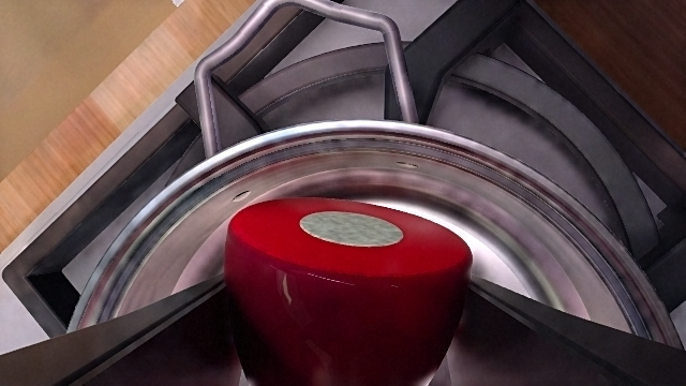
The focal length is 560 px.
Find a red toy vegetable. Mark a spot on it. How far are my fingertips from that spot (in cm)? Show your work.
Where the fingertips would meet: pixel (342, 287), depth ~ 10.4 cm
Red toy vegetable: pixel (376, 327), depth ~ 7.5 cm
Ahead = object depth - fingertip depth = 7.5 - 10.4 = -2.9 cm
Right of the fingertips ~ 0.5 cm
Down from the fingertips ~ 0.0 cm
Total distance = sqrt(ahead**2 + right**2 + down**2) = sqrt((-2.9)**2 + 0.5**2 + 0.0**2) = 2.9 cm
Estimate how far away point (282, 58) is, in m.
0.139
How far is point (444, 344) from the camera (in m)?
0.084
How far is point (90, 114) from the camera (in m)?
0.159
